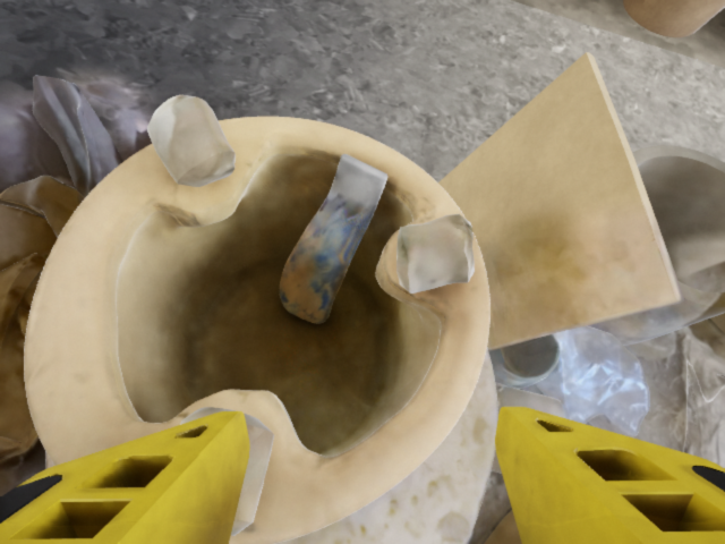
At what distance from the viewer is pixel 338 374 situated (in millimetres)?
384

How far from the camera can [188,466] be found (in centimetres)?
6.6

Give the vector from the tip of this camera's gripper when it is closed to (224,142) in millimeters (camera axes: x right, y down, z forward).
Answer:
(-88, -119, 143)

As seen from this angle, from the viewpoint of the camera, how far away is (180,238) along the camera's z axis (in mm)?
317

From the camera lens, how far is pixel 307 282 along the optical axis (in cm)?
36.5

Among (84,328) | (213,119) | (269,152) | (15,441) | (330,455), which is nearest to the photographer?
(84,328)

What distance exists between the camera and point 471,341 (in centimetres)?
23.4

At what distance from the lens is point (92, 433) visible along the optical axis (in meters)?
0.188

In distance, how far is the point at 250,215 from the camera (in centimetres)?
35.9

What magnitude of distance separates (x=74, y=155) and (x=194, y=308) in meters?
0.425

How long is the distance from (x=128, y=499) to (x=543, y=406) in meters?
0.597

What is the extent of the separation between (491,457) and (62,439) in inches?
14.45

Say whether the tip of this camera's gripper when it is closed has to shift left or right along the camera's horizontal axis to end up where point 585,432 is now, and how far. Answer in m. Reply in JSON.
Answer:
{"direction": "right", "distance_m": 0.041}

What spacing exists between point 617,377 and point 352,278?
408 mm

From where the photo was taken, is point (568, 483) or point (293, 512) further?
point (293, 512)

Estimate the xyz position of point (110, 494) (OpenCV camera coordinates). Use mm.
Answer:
(-39, 34, 58)

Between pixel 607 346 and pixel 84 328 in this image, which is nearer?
pixel 84 328

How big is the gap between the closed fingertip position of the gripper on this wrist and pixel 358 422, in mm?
290

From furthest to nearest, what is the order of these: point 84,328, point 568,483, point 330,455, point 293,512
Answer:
point 330,455 > point 84,328 > point 293,512 > point 568,483

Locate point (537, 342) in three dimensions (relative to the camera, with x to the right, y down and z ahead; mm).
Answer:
(263, 106, 571)

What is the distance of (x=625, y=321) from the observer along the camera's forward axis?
56.7cm

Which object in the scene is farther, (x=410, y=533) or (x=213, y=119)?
(x=410, y=533)

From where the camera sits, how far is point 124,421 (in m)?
0.196

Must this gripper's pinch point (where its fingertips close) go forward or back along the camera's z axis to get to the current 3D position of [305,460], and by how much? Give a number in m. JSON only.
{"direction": "forward", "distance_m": 0.107}

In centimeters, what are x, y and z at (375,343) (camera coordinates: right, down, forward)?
(1.4, 7.6, 40.1)

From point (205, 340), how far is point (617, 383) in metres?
0.545

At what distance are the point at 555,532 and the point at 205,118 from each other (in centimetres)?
24.8
